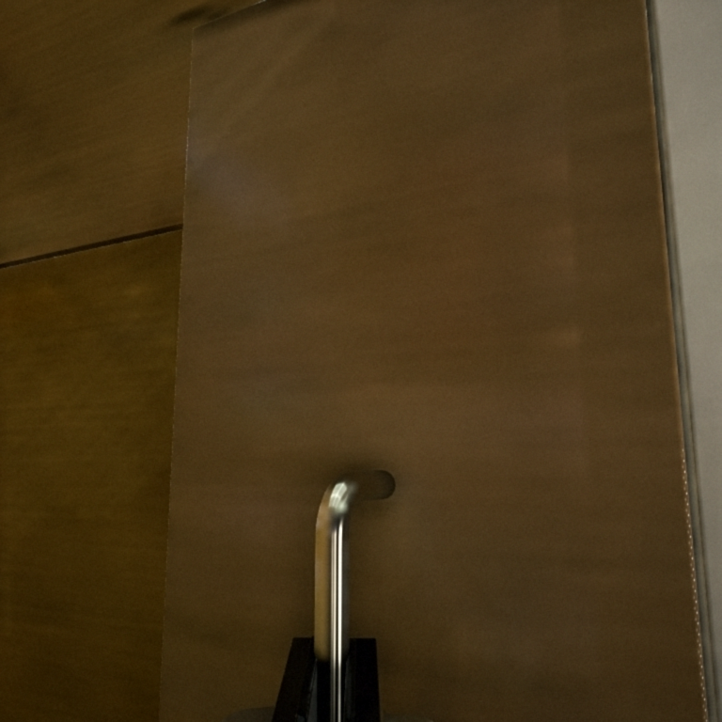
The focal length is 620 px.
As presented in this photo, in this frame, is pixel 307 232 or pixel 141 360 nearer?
pixel 307 232

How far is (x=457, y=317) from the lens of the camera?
172mm

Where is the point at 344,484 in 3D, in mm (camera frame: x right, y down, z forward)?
(-4, 30, 150)

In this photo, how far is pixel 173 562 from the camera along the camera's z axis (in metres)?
0.20

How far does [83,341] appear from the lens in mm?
465

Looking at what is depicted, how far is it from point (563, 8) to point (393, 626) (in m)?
0.17

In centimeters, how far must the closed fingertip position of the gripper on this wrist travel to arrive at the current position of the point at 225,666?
5.1

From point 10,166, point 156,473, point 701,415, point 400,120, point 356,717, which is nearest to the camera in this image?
point 356,717

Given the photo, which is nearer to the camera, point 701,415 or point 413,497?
point 413,497

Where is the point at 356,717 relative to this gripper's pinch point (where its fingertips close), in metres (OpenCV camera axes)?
(0.006, -0.010, -0.034)

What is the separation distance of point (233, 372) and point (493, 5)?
0.445ft

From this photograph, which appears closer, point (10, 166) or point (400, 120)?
point (400, 120)

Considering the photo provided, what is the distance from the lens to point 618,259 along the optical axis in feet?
0.51

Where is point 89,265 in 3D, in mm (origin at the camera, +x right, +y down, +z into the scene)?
(-207, -73, 475)

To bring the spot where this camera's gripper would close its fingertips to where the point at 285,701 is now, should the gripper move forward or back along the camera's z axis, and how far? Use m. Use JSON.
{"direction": "back", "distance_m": 0.029}

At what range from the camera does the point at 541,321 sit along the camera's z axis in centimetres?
16.1

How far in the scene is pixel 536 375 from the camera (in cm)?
16.0

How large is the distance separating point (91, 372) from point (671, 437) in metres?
0.41

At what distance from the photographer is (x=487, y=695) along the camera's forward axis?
0.15 metres

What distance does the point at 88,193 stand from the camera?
488 mm

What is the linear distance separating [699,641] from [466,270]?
10.4 centimetres

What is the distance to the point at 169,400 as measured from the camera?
0.42 m

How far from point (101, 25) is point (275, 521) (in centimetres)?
49.6

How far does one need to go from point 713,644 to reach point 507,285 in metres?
0.17

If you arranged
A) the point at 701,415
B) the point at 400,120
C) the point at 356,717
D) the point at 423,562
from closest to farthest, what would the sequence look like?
1. the point at 356,717
2. the point at 423,562
3. the point at 400,120
4. the point at 701,415

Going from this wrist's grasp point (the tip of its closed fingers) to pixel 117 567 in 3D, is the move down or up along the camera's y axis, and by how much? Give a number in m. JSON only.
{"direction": "down", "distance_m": 0.061}

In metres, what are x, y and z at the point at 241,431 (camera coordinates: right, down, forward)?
(-0.038, 0.022, 0.198)
